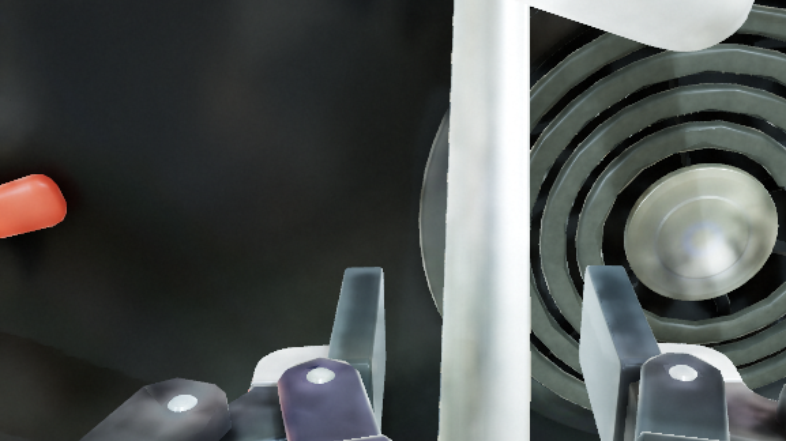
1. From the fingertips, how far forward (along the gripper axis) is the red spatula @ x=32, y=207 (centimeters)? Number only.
10.9
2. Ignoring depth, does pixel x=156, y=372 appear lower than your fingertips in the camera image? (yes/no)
yes
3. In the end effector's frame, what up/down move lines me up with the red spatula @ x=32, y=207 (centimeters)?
down by 2.2
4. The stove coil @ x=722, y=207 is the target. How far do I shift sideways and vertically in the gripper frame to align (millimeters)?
right by 80; down by 20
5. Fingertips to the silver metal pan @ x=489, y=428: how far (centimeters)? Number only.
7.0
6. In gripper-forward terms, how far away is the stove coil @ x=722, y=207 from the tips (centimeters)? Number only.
10.6
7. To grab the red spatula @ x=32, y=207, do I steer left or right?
left
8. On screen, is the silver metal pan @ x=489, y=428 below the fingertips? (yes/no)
yes
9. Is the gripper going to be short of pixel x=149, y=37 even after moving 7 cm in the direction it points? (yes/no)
yes
